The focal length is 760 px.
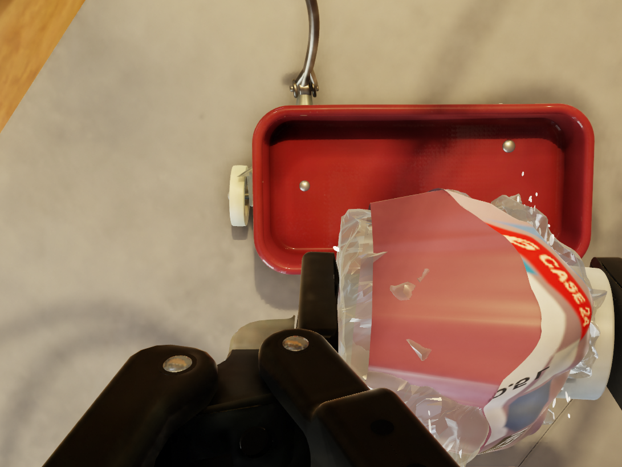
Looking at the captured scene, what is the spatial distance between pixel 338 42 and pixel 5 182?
12.6 centimetres

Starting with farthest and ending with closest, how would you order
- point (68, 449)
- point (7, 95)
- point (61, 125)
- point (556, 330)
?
1. point (7, 95)
2. point (61, 125)
3. point (556, 330)
4. point (68, 449)

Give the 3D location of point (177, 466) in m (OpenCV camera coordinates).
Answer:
(-0.020, 0.035, 0.116)

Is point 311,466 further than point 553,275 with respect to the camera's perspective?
No

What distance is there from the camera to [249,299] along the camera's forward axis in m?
0.272

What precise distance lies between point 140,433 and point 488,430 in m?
0.071

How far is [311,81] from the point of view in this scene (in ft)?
0.781

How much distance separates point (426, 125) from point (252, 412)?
0.142 meters

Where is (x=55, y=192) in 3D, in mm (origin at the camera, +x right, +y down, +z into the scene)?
(-89, -14, 267)

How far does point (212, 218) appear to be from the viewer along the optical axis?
26.8cm

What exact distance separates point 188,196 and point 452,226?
144 mm

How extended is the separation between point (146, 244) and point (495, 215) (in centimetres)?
15.9

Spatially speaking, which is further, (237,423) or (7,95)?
(7,95)

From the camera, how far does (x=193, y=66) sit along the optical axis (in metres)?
0.259

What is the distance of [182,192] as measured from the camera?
0.873 ft

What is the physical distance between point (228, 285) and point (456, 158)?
9.3 cm

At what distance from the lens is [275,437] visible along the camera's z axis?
0.120 metres

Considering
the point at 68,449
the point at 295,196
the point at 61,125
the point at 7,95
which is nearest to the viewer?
the point at 68,449

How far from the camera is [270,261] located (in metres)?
0.225

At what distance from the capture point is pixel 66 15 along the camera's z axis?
38.95 inches

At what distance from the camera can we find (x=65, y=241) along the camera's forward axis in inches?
10.62

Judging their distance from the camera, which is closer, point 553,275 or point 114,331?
point 553,275

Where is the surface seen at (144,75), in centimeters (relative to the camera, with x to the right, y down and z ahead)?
(-5.7, -5.4, 25.9)
